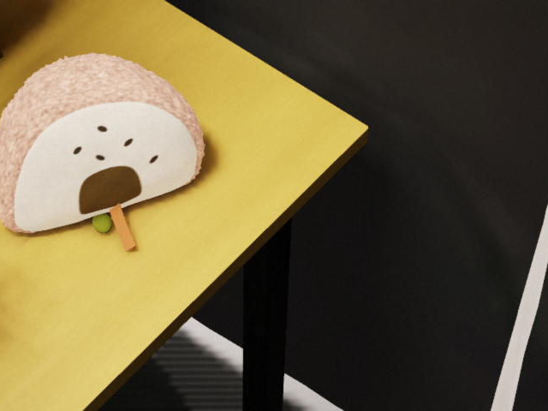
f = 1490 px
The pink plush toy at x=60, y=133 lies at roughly 4.8 ft from the camera.
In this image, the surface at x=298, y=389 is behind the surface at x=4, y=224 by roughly 2.5 ft.
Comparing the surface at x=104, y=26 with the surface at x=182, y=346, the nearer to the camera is the surface at x=104, y=26.
